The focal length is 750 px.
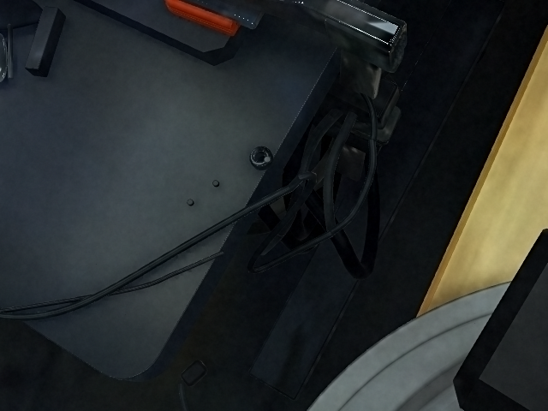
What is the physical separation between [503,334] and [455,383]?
21mm

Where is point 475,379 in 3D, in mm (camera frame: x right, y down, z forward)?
(54, 47, 201)

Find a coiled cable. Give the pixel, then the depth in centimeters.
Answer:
[348,262], 39.3 centimeters

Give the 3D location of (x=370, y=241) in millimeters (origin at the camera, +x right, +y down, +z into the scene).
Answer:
(60, 23, 469)

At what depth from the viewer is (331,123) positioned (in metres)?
0.370

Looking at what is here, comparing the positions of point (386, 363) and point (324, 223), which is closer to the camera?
point (386, 363)

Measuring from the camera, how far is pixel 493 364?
20.0cm

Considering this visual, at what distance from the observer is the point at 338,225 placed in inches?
13.82

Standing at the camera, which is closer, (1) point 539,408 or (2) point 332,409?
(1) point 539,408

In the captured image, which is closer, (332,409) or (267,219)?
(332,409)

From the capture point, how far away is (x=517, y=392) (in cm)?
19.7

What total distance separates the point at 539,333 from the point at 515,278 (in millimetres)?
17

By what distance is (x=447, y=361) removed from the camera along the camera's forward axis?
0.308 m

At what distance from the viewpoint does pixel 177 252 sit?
0.316 metres

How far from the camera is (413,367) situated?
1.016 feet

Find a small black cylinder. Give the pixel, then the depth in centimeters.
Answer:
(261, 151), 32.0 centimeters

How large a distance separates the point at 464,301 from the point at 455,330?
12 mm

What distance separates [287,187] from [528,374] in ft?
0.470

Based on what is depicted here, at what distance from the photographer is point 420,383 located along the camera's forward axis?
307mm
